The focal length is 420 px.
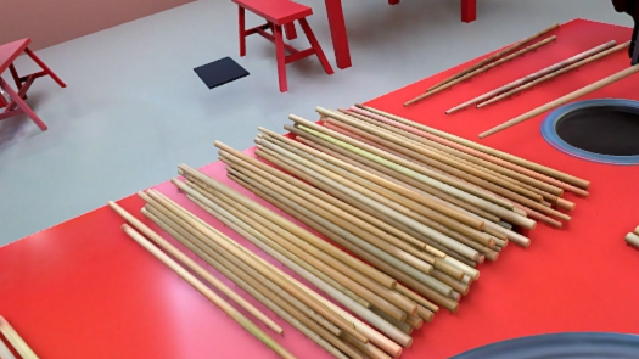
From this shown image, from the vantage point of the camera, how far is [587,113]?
447mm

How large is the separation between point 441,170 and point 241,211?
7.53 inches

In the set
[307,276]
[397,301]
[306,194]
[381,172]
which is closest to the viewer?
[397,301]

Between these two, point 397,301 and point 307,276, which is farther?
point 307,276

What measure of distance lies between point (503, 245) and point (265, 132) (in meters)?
0.290

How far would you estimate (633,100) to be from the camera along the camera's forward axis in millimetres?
437

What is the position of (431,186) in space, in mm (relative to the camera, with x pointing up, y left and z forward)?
(-7, -99, 372)

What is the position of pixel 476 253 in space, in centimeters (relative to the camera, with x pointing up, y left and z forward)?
(-5.4, -11.3, 30.1)

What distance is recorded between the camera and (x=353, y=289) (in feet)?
0.953

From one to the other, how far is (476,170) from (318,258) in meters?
0.164

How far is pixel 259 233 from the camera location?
14.58 inches

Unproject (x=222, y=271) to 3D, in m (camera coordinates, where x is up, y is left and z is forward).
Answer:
(-0.078, 0.081, 0.350)

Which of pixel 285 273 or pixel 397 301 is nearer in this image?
pixel 397 301

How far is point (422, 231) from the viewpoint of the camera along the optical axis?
1.087ft

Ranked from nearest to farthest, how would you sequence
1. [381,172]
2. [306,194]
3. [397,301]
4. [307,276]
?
[397,301]
[307,276]
[306,194]
[381,172]

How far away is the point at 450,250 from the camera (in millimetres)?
317

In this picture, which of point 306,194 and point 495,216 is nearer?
point 495,216

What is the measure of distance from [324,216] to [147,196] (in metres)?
0.204

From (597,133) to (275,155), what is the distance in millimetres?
332

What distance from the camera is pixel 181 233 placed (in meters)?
0.394

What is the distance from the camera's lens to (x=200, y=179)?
437mm

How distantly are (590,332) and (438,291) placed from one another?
9.0 cm

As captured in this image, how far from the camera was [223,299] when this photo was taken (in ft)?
1.061
